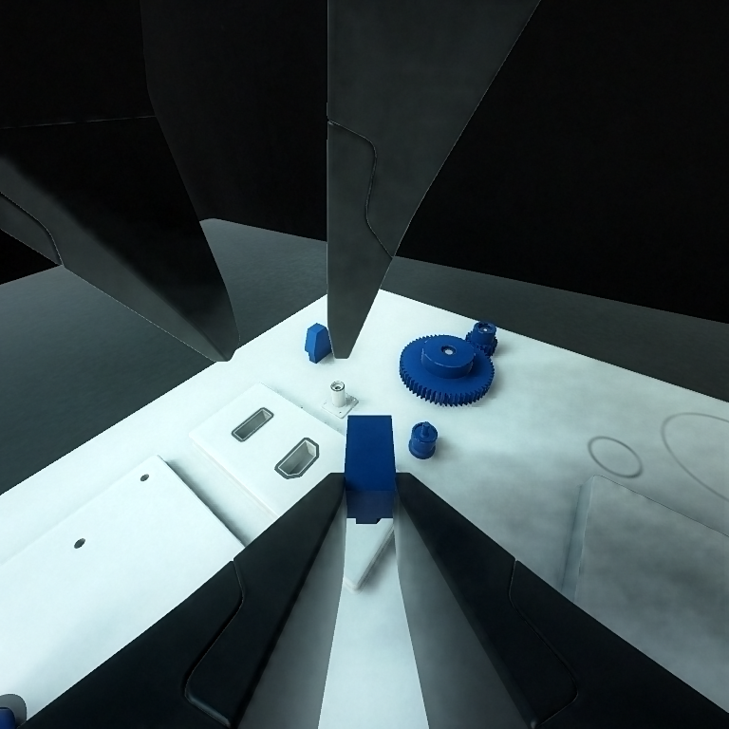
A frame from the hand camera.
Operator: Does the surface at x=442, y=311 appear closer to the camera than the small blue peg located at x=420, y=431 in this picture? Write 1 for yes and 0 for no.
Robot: 0
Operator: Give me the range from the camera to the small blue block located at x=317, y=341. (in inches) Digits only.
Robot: 8
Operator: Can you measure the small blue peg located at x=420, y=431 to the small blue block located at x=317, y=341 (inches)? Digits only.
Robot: 4
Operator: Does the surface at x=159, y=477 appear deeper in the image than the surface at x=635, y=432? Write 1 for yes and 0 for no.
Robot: 0
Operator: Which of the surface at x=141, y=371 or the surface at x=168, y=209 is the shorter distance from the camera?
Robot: surface at x=168, y=209
